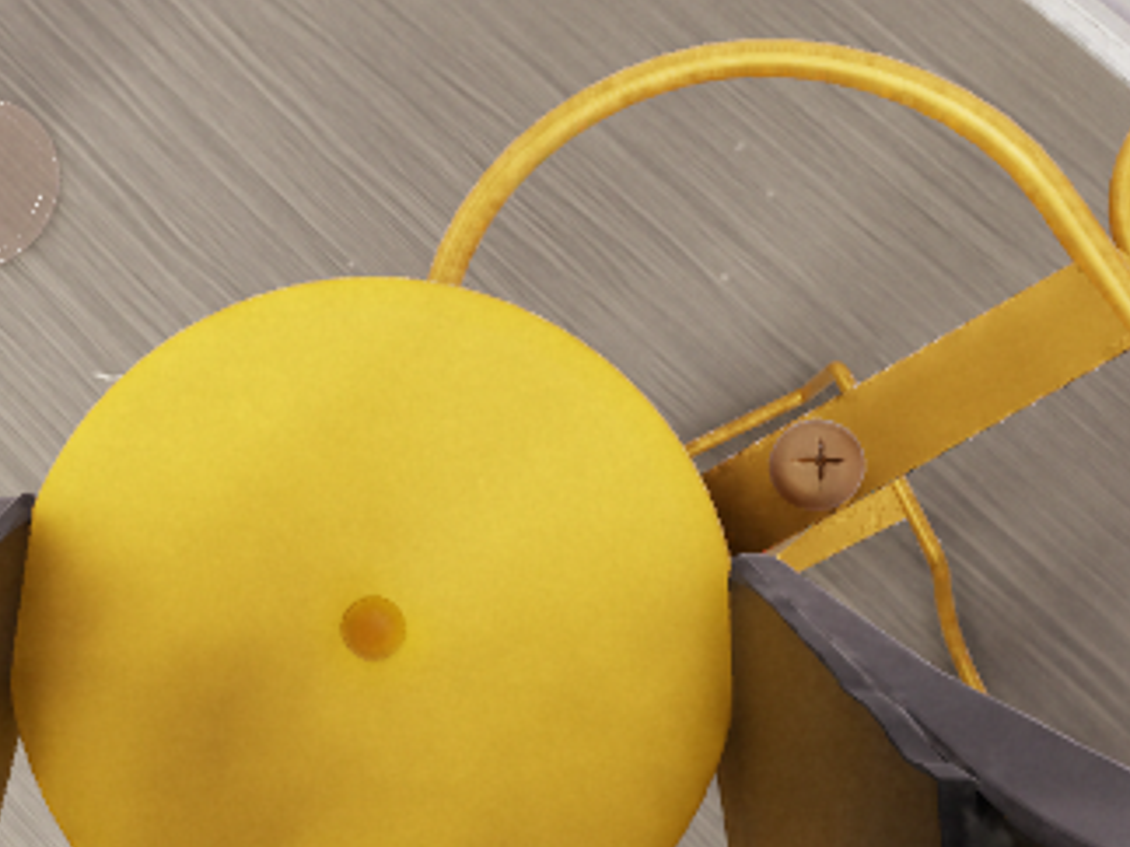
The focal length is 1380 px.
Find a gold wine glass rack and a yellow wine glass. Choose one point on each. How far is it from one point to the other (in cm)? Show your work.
Gold wine glass rack: pixel (1100, 299), depth ≈ 15.5 cm
Yellow wine glass: pixel (432, 698), depth ≈ 14.5 cm
Offset across the image ≈ 8.7 cm
Depth offset = 15.5 - 14.5 = 1.0 cm
Total distance = √(offset across the image² + depth offset²) = √(8.7² + 1.0²) = 8.8 cm
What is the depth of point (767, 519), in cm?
16.0
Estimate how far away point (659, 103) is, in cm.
50.9
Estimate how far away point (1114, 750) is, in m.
0.460
